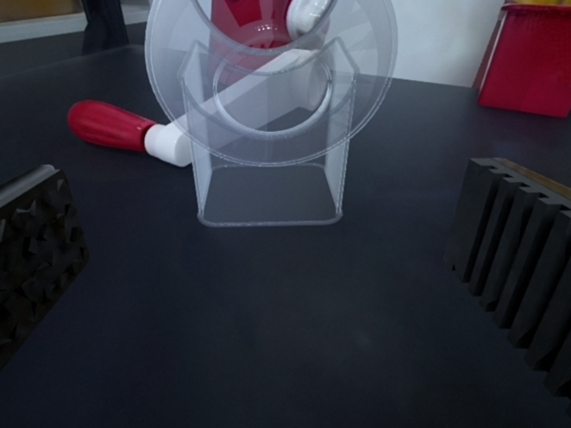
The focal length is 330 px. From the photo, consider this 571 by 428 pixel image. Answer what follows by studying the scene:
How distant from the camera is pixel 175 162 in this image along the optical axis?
179 mm

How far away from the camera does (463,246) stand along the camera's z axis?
7.0cm

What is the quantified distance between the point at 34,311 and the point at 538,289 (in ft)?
0.263

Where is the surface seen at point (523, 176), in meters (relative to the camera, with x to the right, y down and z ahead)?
(0.040, -0.007, 0.059)

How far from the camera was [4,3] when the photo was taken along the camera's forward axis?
38.4cm

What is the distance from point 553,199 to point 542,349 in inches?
0.85

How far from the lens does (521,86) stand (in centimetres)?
25.7

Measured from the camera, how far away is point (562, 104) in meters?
0.251

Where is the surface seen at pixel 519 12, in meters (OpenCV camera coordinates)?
(0.165, -0.146, 0.241)

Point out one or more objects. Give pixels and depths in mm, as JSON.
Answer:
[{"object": "clear plastic grater housing", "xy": [223, 44], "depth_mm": 76}]

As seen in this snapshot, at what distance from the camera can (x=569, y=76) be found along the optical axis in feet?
0.800

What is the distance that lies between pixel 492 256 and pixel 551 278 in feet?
0.044

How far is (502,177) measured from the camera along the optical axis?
60 millimetres

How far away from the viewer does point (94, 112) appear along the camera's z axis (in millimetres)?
188
